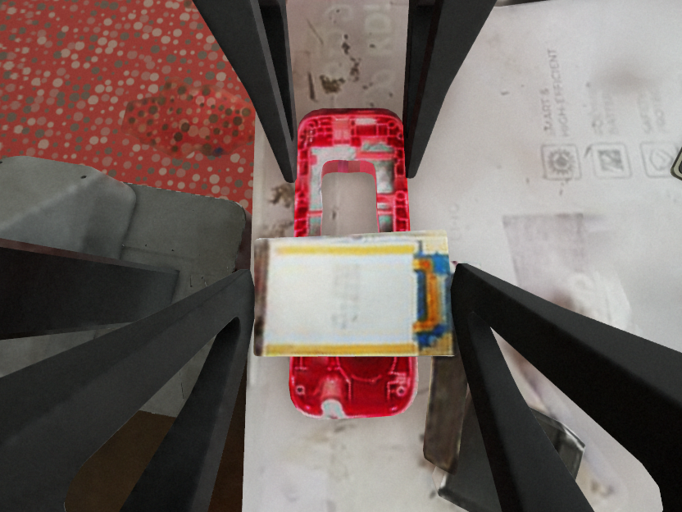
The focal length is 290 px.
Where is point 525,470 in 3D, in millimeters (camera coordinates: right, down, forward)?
(39, 45, 59)

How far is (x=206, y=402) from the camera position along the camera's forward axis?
0.235ft

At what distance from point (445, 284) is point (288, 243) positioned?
0.170 ft

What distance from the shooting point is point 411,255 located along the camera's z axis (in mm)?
92

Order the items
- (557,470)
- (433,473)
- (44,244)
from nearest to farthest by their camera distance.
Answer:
(557,470), (433,473), (44,244)

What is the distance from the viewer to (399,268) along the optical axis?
3.62 inches

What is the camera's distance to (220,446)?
0.073 meters

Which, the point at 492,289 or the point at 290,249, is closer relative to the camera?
the point at 492,289

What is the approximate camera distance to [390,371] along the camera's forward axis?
10.6cm

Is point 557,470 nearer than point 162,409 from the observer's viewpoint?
Yes

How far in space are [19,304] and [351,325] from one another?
50.0cm

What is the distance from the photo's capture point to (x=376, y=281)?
0.300ft

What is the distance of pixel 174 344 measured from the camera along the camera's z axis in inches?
2.12

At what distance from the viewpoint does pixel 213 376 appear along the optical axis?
7.5 centimetres

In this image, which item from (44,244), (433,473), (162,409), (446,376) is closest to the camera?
(446,376)

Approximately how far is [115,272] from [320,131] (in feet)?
1.805

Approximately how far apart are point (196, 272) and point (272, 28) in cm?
67.2

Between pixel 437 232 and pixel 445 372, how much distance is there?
0.044m

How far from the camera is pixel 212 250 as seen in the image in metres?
0.697

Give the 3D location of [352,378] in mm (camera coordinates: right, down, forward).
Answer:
(5, 45, 107)

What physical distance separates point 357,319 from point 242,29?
0.283 feet

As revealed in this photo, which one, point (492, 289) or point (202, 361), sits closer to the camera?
point (492, 289)

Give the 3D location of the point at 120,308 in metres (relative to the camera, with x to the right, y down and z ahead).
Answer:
(-0.397, 0.094, 0.539)
